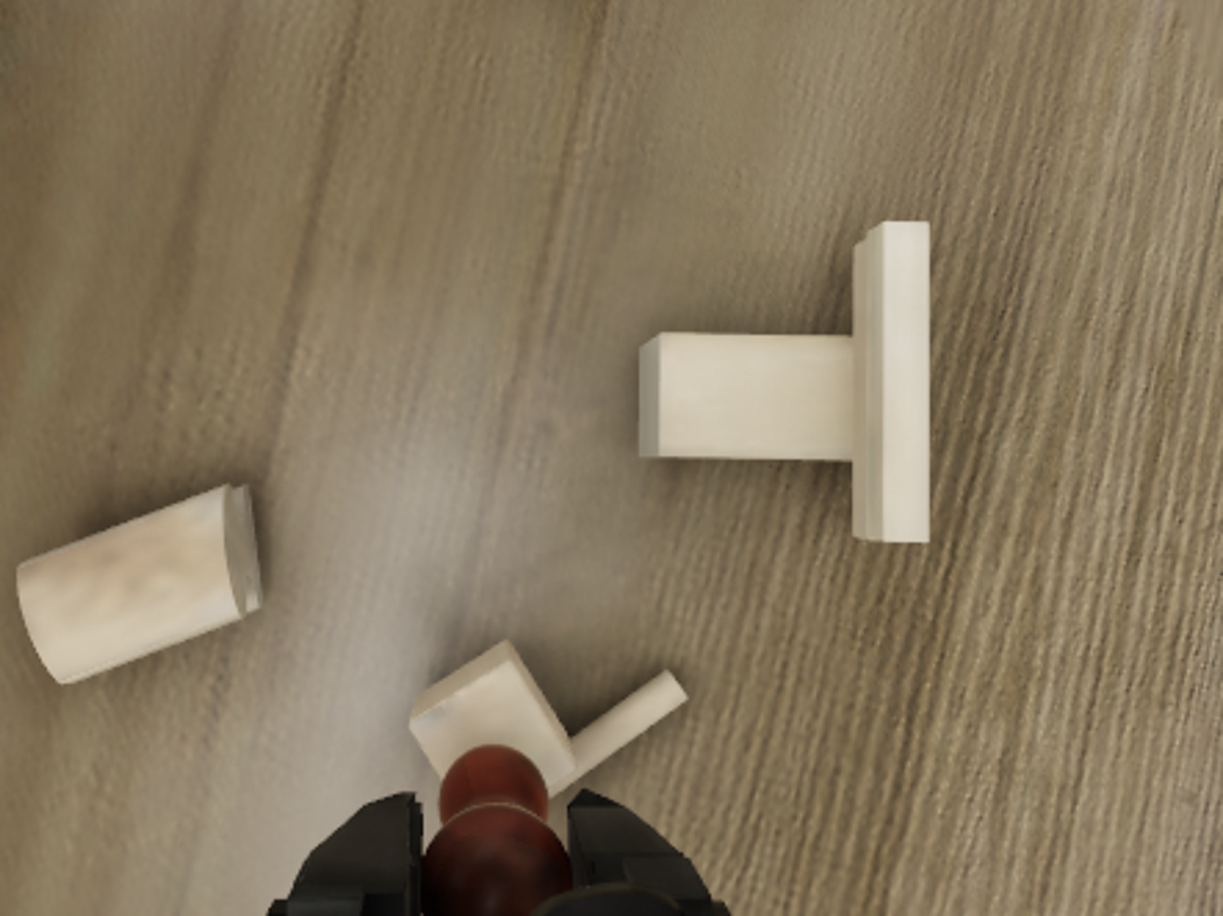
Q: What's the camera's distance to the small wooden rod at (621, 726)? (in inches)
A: 9.5
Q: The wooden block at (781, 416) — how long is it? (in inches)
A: 2.0
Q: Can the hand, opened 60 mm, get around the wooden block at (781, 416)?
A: yes
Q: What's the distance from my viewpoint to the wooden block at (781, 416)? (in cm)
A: 22.5
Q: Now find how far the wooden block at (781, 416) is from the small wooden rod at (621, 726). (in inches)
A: 3.5
